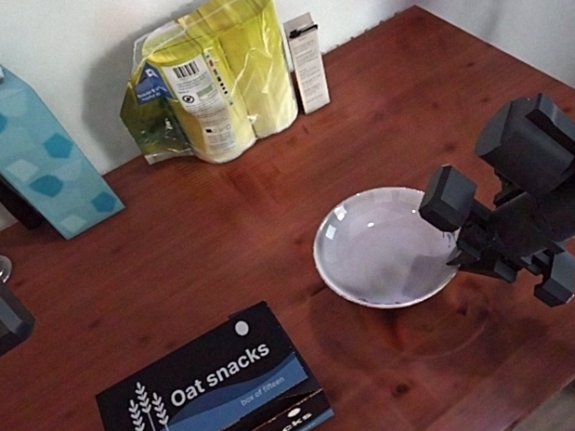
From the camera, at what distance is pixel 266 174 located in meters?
0.892

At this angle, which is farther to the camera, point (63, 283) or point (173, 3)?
point (173, 3)

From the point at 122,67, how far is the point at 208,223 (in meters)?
0.315

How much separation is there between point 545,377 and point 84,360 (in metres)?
0.623

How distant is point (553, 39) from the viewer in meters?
1.485

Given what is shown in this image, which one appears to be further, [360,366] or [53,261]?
[53,261]

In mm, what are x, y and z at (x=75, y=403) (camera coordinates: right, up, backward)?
(-285, -258, -690)

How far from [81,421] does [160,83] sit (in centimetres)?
51.6

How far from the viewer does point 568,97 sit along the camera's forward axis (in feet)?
2.730

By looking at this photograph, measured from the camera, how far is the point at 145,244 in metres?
0.853

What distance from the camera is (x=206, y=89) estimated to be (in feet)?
2.729

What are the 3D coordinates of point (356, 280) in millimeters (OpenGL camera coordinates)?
(84, -78, -588)

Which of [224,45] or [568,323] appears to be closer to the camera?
[568,323]

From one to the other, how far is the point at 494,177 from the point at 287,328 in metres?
0.399

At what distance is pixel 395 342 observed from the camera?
0.627 metres

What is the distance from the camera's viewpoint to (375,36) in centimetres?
108.6

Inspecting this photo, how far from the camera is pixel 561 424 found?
1147 millimetres

